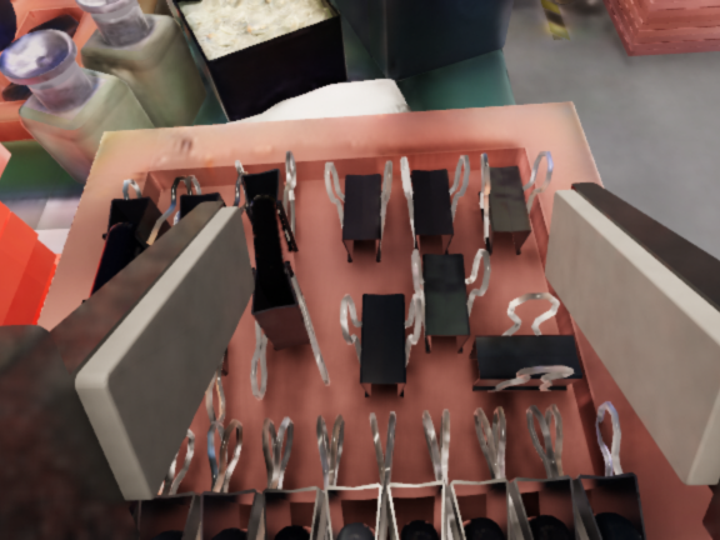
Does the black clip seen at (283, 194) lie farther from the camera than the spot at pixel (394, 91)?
no
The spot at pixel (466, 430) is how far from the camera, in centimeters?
15.9 centimeters
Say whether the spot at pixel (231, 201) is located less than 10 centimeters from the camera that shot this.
no
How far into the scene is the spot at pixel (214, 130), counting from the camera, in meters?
0.224 meters
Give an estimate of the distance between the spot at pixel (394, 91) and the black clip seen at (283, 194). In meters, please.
0.207 meters
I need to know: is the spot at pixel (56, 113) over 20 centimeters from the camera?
yes
